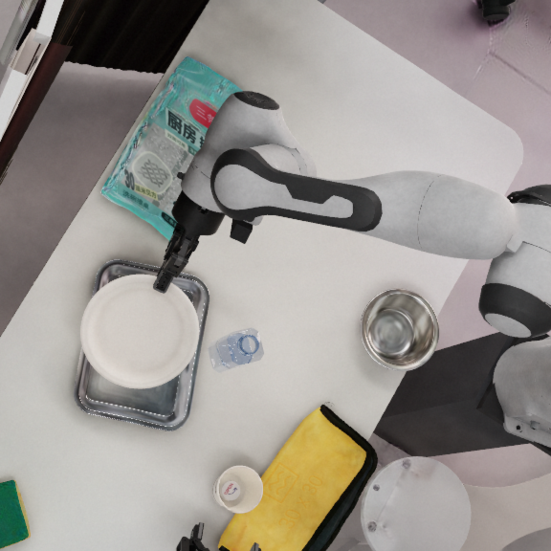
Does the white plate measure less than 0.4 meters from side to side? Return a boolean.

True

With the gripper opened to 0.2 meters, will the steel bowl fit between the fingers? Return a boolean.

True

Is the width of the white paper cup above 0.13 meters? Return a boolean.

False

